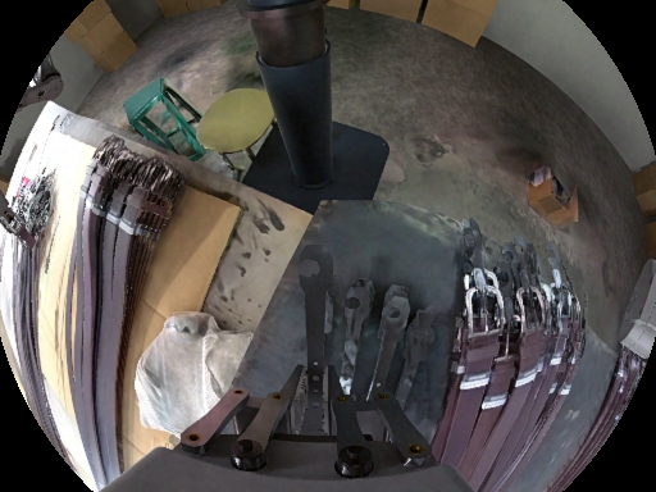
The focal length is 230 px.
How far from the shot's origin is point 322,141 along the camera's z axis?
61.9 cm

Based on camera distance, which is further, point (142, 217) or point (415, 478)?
point (142, 217)

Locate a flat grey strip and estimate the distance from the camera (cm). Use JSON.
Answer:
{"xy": [393, 328], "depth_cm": 22.3}

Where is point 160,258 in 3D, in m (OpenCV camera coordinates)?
(-0.269, 0.020, 0.310)

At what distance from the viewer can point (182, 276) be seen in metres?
0.305

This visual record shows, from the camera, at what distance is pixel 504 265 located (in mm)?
214

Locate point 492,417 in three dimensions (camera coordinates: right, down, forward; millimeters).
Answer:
(203, 211, 182)

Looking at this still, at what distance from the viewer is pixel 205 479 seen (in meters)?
0.032

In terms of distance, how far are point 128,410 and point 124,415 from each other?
0.031 metres

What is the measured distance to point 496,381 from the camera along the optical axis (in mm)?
184

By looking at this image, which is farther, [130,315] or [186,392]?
[130,315]

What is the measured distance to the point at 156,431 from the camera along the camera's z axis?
0.259 m

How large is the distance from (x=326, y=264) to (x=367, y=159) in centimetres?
84.8

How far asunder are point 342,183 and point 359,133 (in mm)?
258

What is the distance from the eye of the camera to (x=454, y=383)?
0.201m

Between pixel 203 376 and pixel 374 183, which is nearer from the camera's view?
pixel 203 376

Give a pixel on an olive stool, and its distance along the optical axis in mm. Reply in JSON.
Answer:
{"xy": [221, 130], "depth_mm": 823}

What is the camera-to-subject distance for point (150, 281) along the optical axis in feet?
0.999

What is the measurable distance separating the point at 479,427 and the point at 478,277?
0.194 metres
